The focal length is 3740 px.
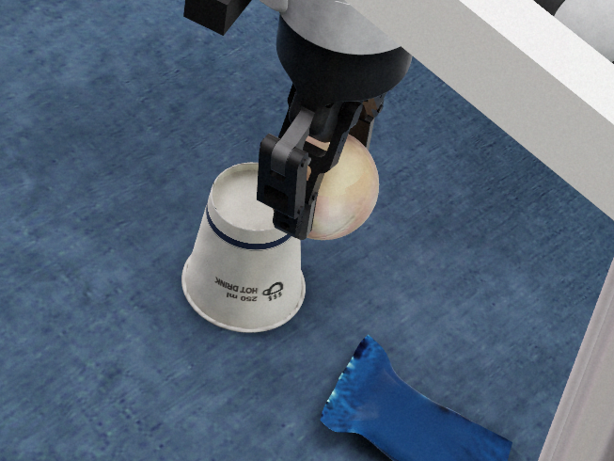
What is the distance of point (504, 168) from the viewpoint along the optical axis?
235.2cm

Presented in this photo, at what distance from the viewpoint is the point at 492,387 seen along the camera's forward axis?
7.367 feet

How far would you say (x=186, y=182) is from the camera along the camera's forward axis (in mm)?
2321

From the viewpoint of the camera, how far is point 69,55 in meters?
2.38

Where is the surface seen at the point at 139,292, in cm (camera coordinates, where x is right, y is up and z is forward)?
(-10.1, -3.7, 226.5)

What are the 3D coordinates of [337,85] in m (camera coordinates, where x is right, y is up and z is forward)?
(0.016, 0.078, 2.012)

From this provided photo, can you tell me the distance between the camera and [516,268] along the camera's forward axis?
230.4cm

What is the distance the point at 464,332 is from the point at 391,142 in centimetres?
15.3

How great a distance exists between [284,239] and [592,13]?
1.292 ft

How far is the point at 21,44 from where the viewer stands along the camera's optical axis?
2378 millimetres

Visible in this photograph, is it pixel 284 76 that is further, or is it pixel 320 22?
pixel 284 76

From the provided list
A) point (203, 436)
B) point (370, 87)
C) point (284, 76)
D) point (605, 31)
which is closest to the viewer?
point (605, 31)

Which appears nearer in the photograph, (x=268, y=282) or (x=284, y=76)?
(x=268, y=282)

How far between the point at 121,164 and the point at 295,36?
0.35 metres

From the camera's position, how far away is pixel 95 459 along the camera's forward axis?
86.03 inches

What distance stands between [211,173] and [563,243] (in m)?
0.22

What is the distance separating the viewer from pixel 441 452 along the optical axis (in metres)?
2.19
